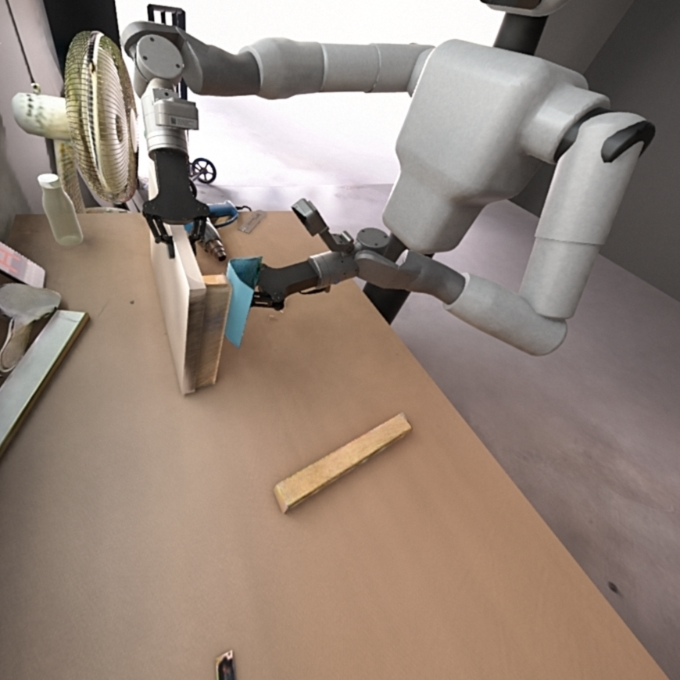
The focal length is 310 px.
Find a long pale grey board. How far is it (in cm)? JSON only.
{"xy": [16, 389], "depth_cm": 45.9}
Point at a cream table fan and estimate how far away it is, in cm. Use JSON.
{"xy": [87, 121], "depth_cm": 74.7}
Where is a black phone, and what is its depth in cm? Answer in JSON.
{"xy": [16, 264], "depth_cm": 58.4}
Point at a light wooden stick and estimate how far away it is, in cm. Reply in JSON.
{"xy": [359, 451], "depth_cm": 49.7}
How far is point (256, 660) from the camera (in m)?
0.334
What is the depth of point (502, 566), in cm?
45.1
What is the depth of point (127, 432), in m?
0.467
